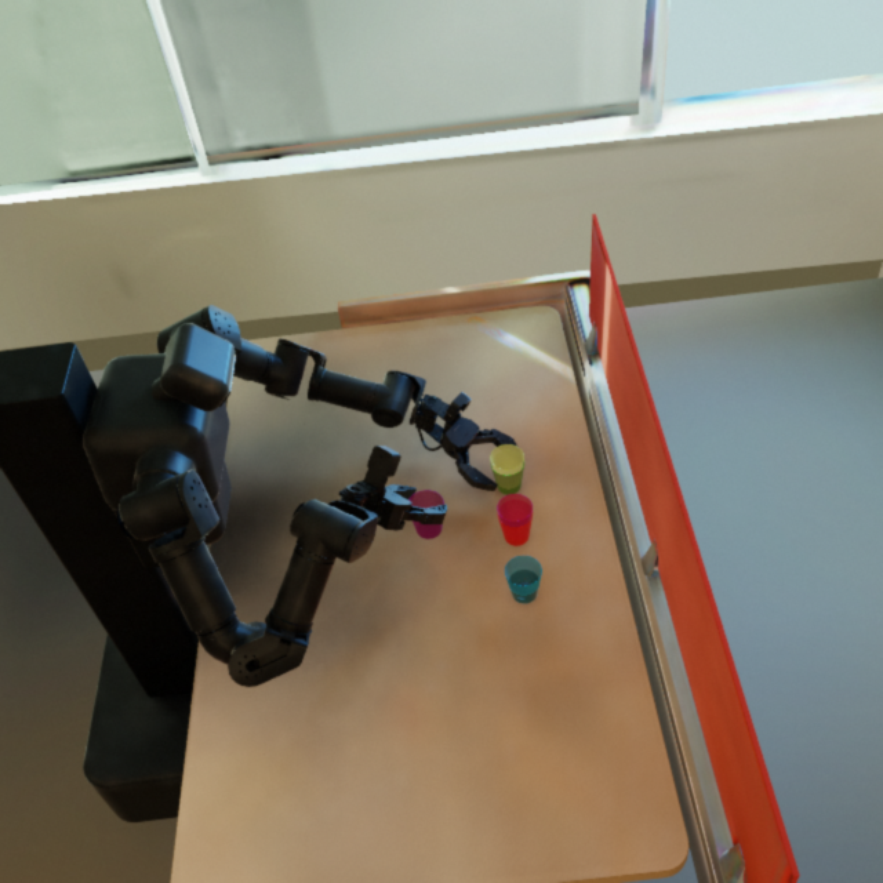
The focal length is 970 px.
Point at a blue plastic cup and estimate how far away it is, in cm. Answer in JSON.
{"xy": [516, 574], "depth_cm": 202.8}
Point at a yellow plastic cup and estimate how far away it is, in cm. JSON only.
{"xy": [513, 461], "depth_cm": 222.6}
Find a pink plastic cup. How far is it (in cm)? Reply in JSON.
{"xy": [520, 512], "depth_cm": 212.8}
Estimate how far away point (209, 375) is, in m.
1.680
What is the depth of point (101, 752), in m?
2.323
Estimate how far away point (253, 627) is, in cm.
172.2
